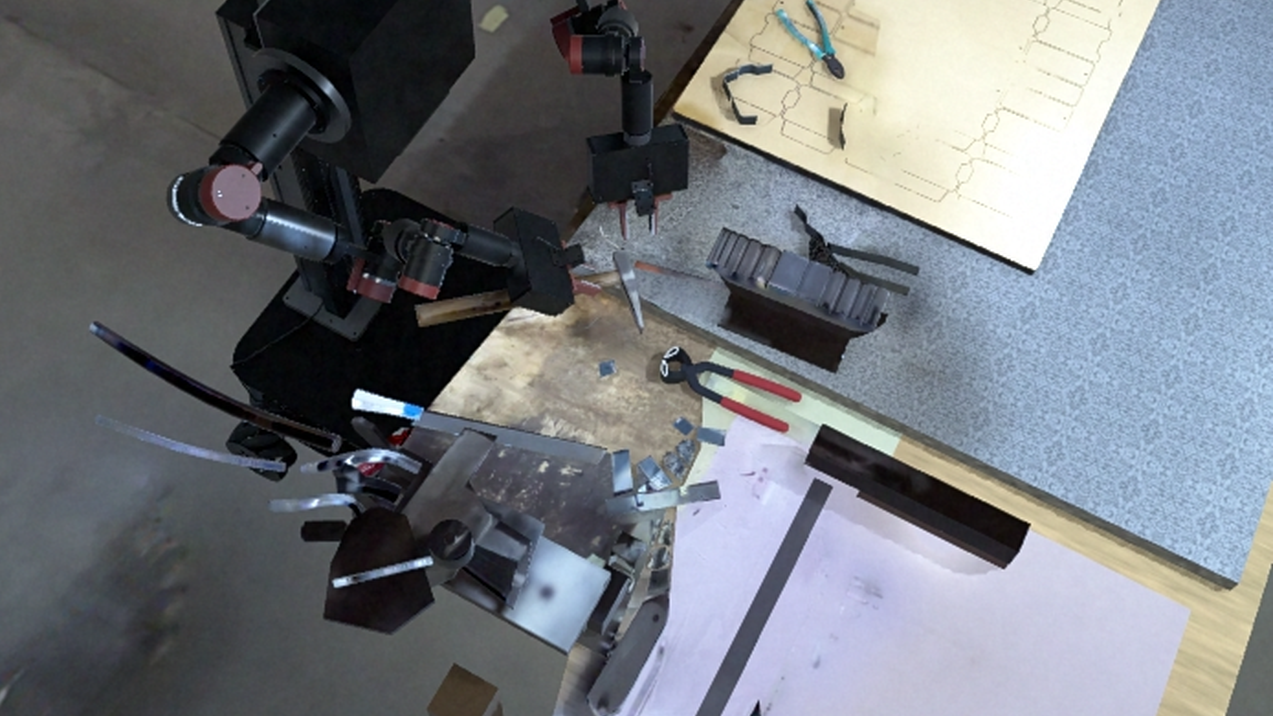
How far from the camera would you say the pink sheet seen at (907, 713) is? Around 181 centimetres.
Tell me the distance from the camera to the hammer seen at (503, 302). Looks like 203 centimetres.
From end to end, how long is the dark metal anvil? About 23 centimetres, I think.
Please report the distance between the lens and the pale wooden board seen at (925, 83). 229 centimetres or so.
